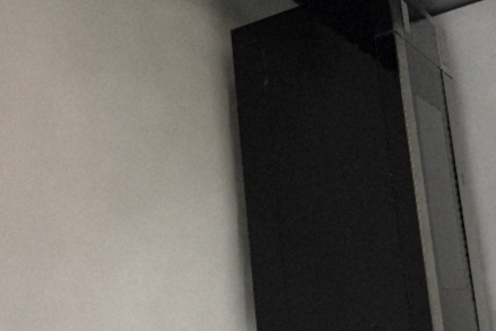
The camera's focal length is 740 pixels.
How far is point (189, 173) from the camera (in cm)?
122.8
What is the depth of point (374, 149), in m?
1.156
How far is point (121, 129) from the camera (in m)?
1.105
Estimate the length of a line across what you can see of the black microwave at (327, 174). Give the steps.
True size ≈ 39.7 cm
Edge pixels: (244, 183), (465, 161)
Apparent size = sqrt((465 - 244)^2 + (183 - 161)^2) = 222 px
